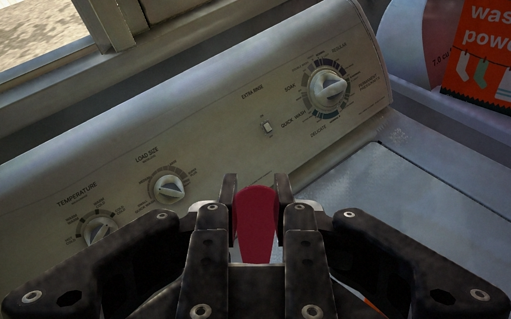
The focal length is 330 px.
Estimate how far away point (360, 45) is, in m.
0.544
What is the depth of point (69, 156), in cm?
40.0
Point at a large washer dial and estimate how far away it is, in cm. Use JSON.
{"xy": [315, 88], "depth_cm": 50.8}
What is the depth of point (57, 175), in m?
0.394
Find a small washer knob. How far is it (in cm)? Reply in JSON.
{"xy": [168, 183], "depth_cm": 43.0}
